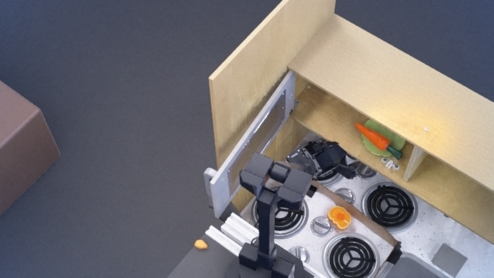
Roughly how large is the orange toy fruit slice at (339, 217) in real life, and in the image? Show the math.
True size ≈ 6.0 cm
Edge pixels: (330, 208), (348, 226)
Apparent size = √((348 − 330)² + (226 − 208)²) = 25 px
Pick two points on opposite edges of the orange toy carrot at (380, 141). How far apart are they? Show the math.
True size ≈ 12.5 cm
Edge pixels: (356, 123), (401, 157)
Apparent size = √((401 − 356)² + (157 − 123)²) = 56 px
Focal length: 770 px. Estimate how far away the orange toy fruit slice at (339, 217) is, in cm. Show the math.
Depth = focal length × true size ÷ apparent size = 770 × 6.0 ÷ 25 = 184.8 cm
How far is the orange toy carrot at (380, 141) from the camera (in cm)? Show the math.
Depth = focal length × true size ÷ apparent size = 770 × 12.5 ÷ 56 = 171.9 cm
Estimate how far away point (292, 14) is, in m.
1.446
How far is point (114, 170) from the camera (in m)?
2.632
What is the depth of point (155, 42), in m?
2.911
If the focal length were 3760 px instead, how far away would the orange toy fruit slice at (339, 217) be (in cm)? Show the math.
Depth = focal length × true size ÷ apparent size = 3760 × 6.0 ÷ 25 = 902.4 cm
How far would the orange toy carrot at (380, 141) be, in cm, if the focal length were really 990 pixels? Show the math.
Depth = focal length × true size ÷ apparent size = 990 × 12.5 ÷ 56 = 221.0 cm
